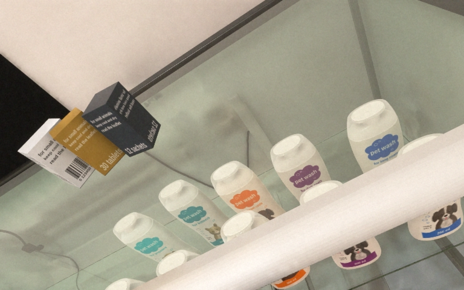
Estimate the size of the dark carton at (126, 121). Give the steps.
True size ≈ 12.9 cm
Endpoints: (94, 94), (154, 144)
Size in the image = √((154 - 94)² + (144 - 94)²) = 78 px
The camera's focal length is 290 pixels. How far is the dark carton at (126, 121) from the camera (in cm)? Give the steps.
Distance = focal length × true size / size in the image = 290 × 12.9 / 78 = 48.0 cm
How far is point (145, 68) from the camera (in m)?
0.71
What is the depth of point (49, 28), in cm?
61.8
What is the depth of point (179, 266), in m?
0.30
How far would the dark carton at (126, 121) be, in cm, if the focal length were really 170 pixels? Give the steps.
Distance = focal length × true size / size in the image = 170 × 12.9 / 78 = 28.1 cm
